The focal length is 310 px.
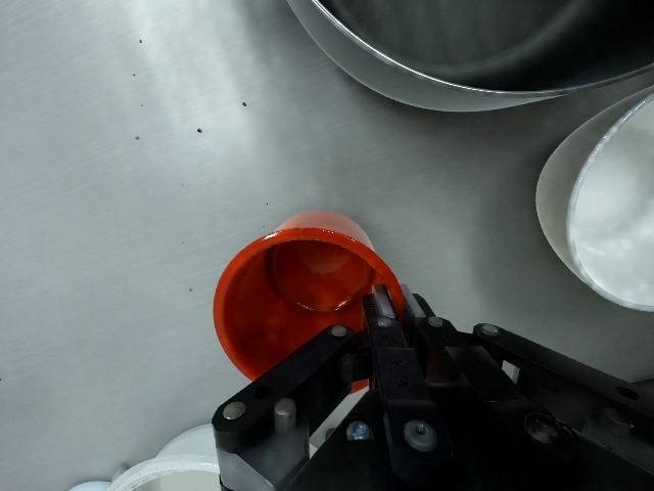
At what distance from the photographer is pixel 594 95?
0.704 ft

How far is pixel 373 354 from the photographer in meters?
0.102

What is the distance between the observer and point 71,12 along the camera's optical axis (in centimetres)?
21.4

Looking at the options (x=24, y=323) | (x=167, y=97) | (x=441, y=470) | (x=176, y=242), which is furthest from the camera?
(x=24, y=323)

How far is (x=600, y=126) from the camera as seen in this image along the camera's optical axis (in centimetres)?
16.1

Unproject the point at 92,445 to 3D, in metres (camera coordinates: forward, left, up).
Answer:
(0.345, 0.263, -0.224)

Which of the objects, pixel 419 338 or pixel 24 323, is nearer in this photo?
pixel 419 338

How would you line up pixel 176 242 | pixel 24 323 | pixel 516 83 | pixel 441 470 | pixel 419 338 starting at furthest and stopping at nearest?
pixel 24 323
pixel 176 242
pixel 516 83
pixel 419 338
pixel 441 470

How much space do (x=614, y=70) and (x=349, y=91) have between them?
14.3 cm

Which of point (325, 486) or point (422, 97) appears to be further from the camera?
point (422, 97)

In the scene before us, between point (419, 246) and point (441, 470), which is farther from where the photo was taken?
point (419, 246)

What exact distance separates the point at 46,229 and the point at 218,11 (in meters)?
0.229

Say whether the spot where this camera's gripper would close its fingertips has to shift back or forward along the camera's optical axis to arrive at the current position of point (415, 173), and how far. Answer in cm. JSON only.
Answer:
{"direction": "forward", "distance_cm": 6.9}

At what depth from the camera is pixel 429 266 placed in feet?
0.852

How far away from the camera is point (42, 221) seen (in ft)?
0.865

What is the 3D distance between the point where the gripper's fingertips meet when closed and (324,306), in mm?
72

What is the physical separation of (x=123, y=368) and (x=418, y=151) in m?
0.344

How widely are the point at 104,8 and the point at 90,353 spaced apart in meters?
0.297

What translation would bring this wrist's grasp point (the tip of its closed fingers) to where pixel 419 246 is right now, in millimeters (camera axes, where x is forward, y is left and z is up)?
(87, -44, 29)

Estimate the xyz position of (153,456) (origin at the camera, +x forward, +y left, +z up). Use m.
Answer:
(0.346, 0.195, -0.237)

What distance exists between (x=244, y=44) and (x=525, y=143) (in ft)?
0.702

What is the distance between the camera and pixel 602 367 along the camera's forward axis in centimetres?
28.2

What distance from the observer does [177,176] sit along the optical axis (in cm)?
24.6

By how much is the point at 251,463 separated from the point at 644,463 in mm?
93

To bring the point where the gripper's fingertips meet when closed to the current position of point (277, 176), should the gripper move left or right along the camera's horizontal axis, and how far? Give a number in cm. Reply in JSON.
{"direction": "left", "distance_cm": 7.2}

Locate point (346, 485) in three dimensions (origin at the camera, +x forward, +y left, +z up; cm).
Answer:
(6.4, -0.4, -5.0)

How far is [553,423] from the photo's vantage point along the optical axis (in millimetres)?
64
